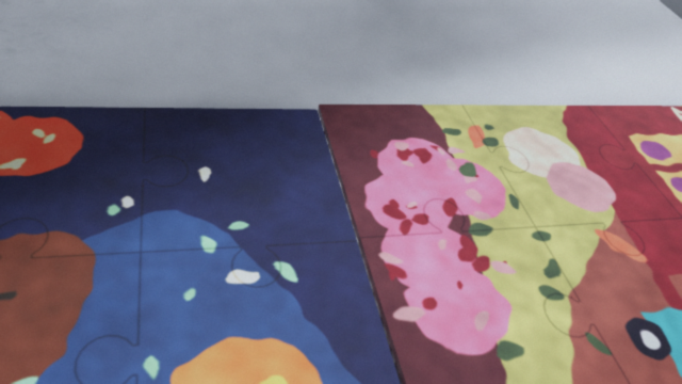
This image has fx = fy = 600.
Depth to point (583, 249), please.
~0.180 m

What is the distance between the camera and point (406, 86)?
~0.235 m

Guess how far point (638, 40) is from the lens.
~0.306 m

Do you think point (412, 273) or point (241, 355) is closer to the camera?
Point (241, 355)

